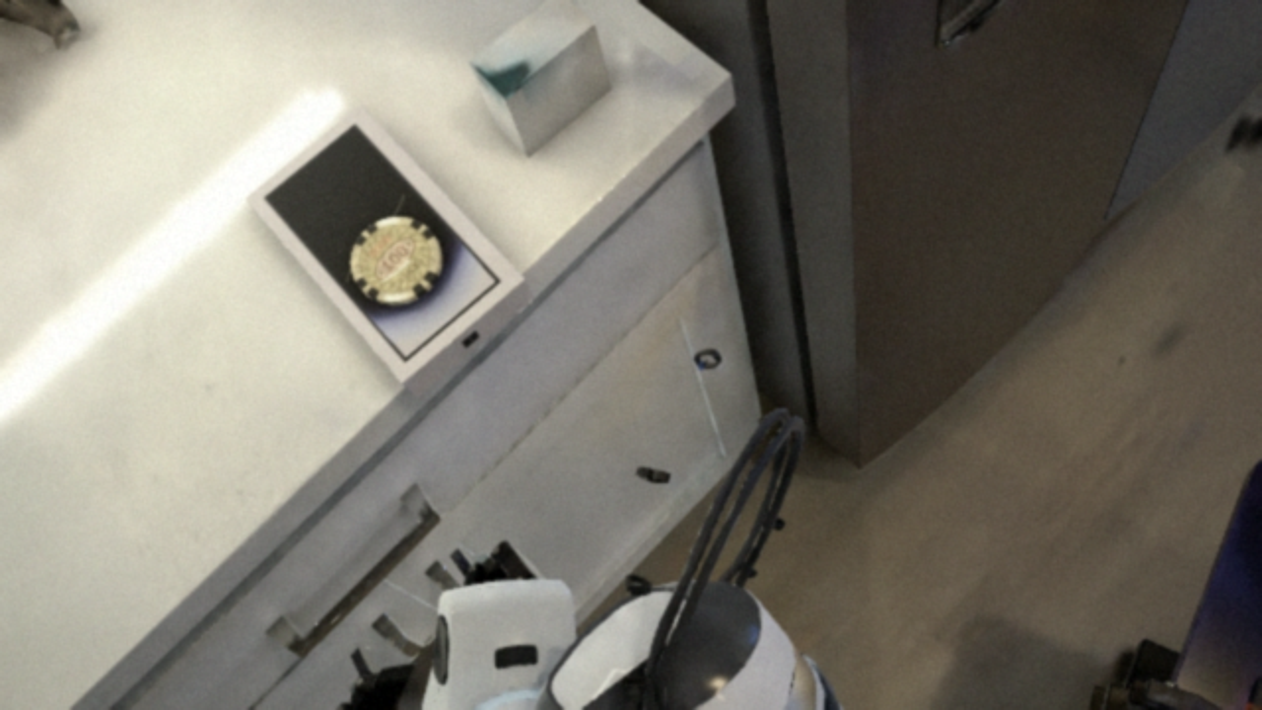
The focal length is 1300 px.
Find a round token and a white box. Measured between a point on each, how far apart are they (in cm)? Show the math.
Round token: pixel (405, 277), depth ≈ 79.8 cm
White box: pixel (363, 162), depth ≈ 84.0 cm
Difference in the image plane ≈ 8.3 cm
Depth difference = 84.0 - 79.8 = 4.2 cm
Distance = sqrt(difference in the image plane^2 + depth difference^2) = sqrt(8.3^2 + 4.2^2) = 9.3 cm
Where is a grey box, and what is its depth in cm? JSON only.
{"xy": [529, 73], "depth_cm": 79.0}
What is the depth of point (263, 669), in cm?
97.2
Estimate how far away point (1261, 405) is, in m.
1.65
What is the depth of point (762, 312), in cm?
139.1
